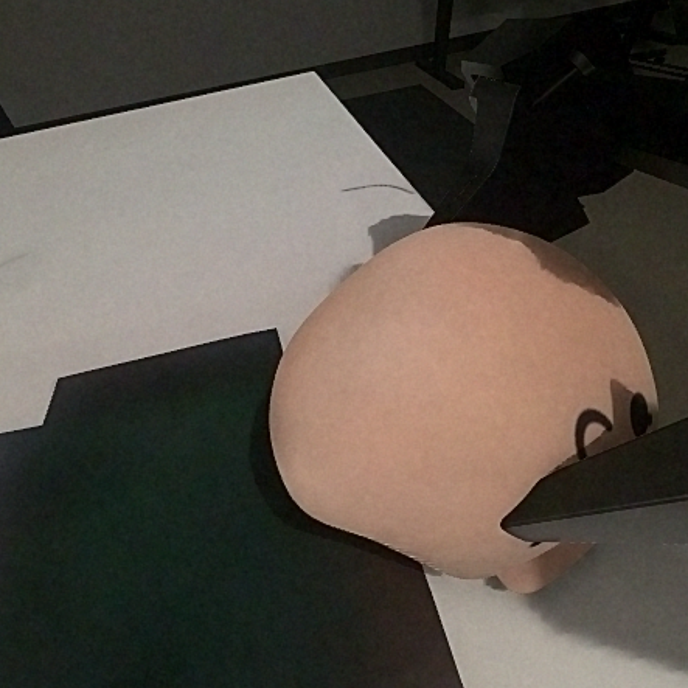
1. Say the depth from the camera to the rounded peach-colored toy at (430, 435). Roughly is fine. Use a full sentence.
The range from the camera to the rounded peach-colored toy at (430, 435) is 8 centimeters.
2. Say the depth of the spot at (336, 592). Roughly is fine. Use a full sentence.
The range from the camera to the spot at (336, 592) is 12 centimeters.
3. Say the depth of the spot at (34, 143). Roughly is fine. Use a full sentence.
The range from the camera to the spot at (34, 143) is 36 centimeters.
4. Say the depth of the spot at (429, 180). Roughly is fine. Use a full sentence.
The range from the camera to the spot at (429, 180) is 163 centimeters.
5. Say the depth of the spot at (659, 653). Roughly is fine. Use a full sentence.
The range from the camera to the spot at (659, 653) is 12 centimeters.
